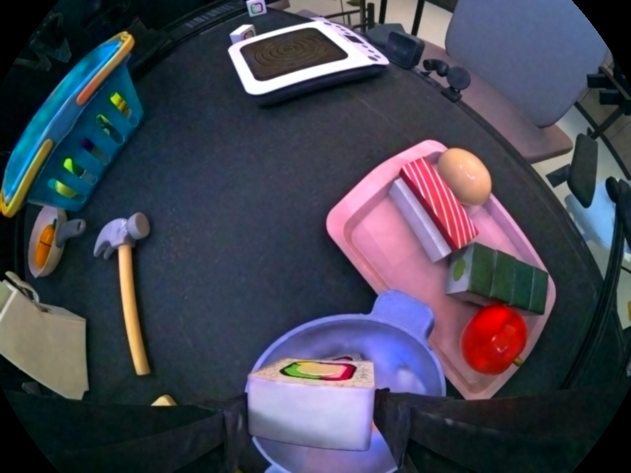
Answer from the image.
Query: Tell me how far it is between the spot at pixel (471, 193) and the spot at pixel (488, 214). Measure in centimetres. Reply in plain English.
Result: From the spot at pixel (471, 193) to the spot at pixel (488, 214) it is 5.2 centimeters.
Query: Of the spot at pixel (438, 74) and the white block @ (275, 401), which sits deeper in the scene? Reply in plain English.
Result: Of the two, the spot at pixel (438, 74) and the white block @ (275, 401), the farther is the spot at pixel (438, 74).
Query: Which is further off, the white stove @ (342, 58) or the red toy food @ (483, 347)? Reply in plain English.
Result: Ranking the white stove @ (342, 58) and the red toy food @ (483, 347) by depth, the farther comes out as the white stove.
